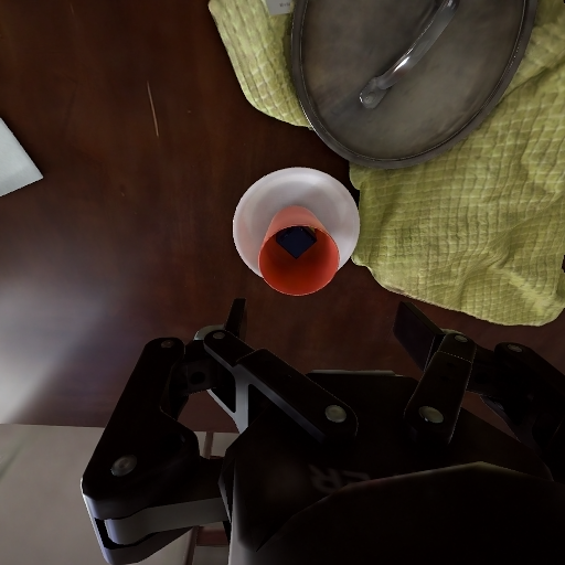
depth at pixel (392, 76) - 0.221 metres
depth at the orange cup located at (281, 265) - 0.319 metres
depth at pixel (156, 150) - 0.294 metres
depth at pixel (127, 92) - 0.266 metres
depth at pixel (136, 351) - 0.452 metres
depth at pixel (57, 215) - 0.329 metres
